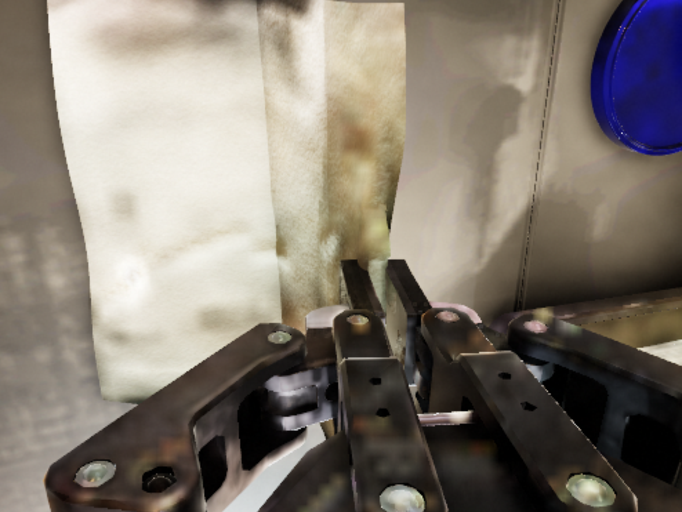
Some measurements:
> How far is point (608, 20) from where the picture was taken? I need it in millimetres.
270
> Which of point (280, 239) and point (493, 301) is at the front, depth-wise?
point (280, 239)
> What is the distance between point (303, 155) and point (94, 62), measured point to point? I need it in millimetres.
84
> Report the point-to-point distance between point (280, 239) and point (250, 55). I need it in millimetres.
75
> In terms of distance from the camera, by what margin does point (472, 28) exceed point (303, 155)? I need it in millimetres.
38
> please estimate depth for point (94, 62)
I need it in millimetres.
206
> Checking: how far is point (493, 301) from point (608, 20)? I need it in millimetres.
146
